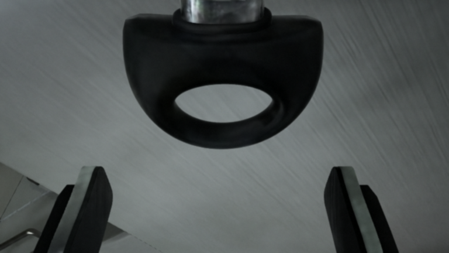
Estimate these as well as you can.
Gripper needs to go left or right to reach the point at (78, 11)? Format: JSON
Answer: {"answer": "left"}
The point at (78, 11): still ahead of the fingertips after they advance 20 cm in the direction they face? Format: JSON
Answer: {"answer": false}
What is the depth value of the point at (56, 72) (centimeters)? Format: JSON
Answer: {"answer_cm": 26.4}
